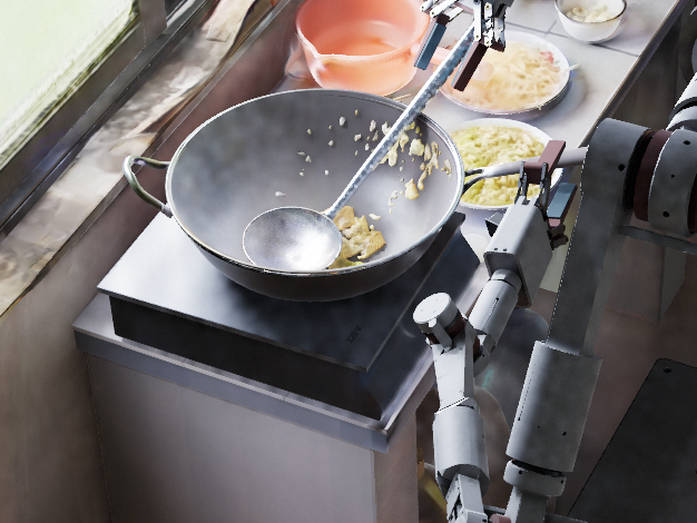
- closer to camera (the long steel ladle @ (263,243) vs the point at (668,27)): The long steel ladle @ (263,243)
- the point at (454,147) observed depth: 2.8m
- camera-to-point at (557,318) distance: 2.2m
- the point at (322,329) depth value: 2.8m
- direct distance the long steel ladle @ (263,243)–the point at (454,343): 0.4m
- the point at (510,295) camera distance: 2.6m
